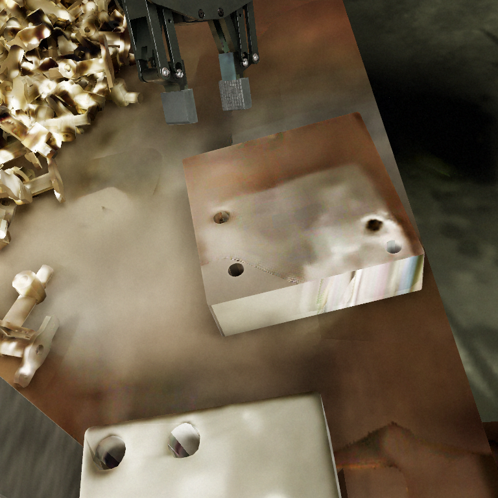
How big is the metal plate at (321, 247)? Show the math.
Physical size ≈ 11.3 cm
Edge pixels: (197, 246), (399, 198)
Size in pixels = √((399 − 197)² + (246 − 198)²) = 208 px
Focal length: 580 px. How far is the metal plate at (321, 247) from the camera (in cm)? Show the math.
Depth = focal length × physical size / size in pixels = 580 × 11.3 / 208 = 31.5 cm
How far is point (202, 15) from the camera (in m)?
0.314
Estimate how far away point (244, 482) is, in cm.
22.9
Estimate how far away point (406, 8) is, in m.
1.863
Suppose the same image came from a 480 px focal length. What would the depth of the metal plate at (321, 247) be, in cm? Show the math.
Depth = focal length × physical size / size in pixels = 480 × 11.3 / 208 = 26.1 cm
